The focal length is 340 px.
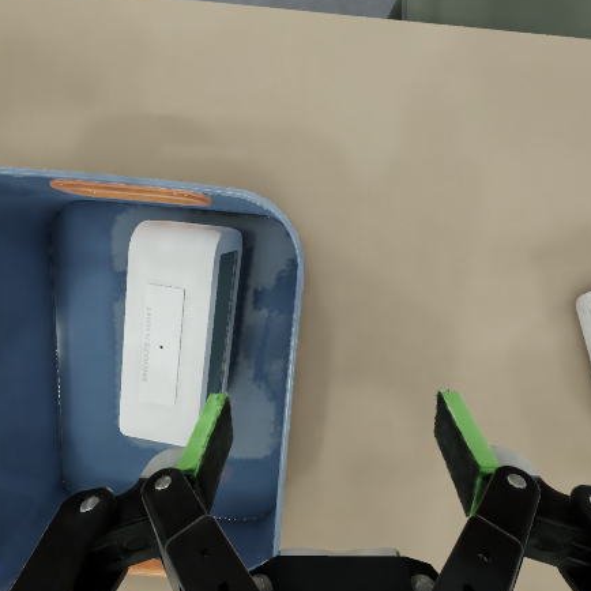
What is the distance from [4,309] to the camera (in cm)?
23.4

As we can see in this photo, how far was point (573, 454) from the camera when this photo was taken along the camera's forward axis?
0.282 m

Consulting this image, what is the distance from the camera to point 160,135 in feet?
0.824

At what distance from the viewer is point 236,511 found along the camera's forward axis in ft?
0.985

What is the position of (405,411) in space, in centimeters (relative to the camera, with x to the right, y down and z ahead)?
(9.2, 9.7, 28.4)

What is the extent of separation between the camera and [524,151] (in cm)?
23.6

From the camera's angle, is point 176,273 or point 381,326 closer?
point 176,273

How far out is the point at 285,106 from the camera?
0.791ft

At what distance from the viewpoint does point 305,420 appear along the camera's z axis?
291mm

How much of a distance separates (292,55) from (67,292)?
239 millimetres

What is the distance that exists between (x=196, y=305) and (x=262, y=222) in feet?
0.286

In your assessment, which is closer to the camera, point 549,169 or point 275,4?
point 549,169

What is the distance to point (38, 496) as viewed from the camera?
282mm

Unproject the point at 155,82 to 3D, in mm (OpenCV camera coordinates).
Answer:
(-99, -151, 244)

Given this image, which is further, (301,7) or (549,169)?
(301,7)

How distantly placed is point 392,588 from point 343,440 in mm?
223

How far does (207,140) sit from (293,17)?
0.335ft

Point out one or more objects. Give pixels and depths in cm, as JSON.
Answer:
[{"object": "white rounded box", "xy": [169, 334], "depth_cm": 19.4}]
